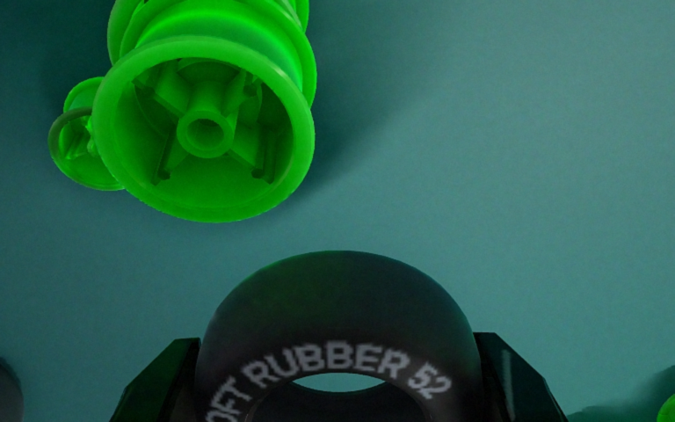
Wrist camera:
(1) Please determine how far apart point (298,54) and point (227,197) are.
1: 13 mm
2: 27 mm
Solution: 2: 27 mm
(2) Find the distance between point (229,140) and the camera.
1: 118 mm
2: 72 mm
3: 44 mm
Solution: 1: 118 mm
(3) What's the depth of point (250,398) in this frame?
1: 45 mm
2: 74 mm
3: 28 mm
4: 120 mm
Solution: 4: 120 mm
